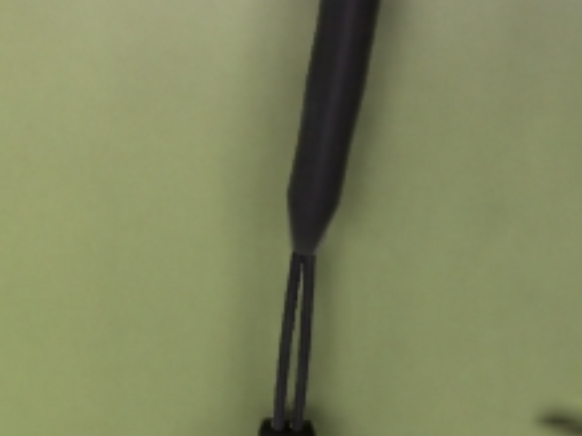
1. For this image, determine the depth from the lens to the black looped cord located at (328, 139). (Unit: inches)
6.5 inches
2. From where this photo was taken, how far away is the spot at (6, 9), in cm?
16.7 centimeters
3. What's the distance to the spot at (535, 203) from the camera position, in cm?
17.6 centimeters
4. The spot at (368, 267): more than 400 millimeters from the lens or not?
no
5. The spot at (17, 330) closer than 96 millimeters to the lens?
no
